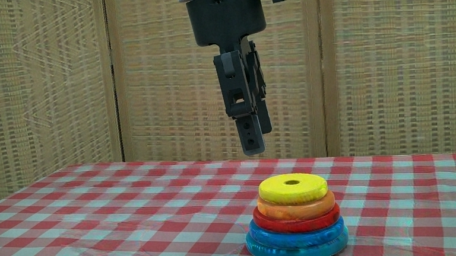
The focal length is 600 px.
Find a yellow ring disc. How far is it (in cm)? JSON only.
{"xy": [280, 191], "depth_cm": 65.9}
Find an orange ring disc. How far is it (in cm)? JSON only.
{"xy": [287, 213], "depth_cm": 64.7}
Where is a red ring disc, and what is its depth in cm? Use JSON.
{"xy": [263, 224], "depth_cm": 66.2}
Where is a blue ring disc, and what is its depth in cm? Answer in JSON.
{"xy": [268, 239], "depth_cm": 65.3}
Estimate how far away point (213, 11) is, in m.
0.585
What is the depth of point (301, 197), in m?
0.650
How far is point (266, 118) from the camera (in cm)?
68.0
